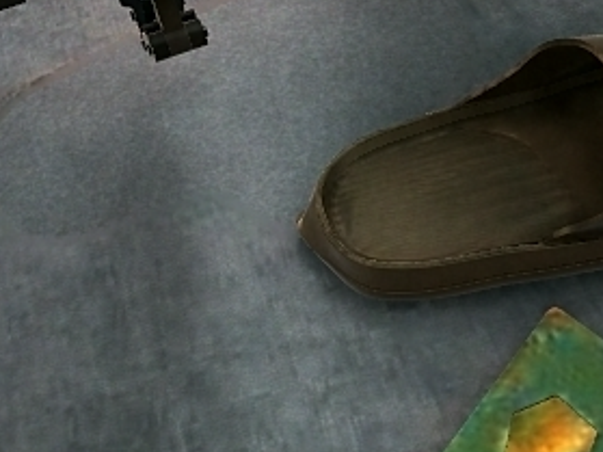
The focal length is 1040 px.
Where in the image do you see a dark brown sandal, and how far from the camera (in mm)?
(431, 187), 525 mm

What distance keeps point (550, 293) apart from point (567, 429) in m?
0.087

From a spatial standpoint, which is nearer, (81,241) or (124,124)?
(81,241)

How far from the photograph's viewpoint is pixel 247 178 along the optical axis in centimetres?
57.7

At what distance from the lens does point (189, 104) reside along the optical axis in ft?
2.011

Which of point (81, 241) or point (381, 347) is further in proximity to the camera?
point (81, 241)

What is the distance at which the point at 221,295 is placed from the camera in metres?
0.540

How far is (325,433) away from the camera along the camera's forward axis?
1.605 feet

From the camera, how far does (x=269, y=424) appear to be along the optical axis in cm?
49.6

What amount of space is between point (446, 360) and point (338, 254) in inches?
2.87

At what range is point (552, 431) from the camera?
0.443 m

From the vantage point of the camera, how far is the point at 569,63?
530 millimetres

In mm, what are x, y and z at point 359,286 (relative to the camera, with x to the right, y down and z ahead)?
(29, 30, 516)

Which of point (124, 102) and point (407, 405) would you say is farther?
point (124, 102)

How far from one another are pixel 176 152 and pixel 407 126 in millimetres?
138

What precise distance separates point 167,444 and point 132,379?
0.041m

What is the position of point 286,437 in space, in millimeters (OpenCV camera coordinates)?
(-7, 100, 491)

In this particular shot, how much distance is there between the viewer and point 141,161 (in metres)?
0.596
